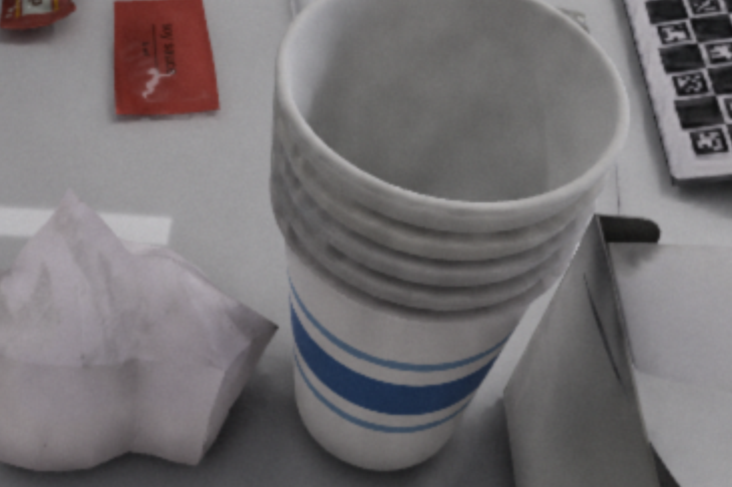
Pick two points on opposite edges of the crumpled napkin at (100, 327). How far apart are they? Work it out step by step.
True size ≈ 8.5 cm
Opposite edges: (16, 466), (151, 246)
Apparent size = √((151 − 16)² + (466 − 246)²) = 258 px
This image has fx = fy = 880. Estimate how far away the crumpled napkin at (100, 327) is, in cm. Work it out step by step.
Distance = focal length × true size ÷ apparent size = 880 × 8.5 ÷ 258 = 29.0 cm
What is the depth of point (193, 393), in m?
0.289
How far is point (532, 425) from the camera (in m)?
0.295
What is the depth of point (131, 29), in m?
0.447
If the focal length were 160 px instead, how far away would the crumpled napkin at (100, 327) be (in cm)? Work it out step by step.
Distance = focal length × true size ÷ apparent size = 160 × 8.5 ÷ 258 = 5.3 cm
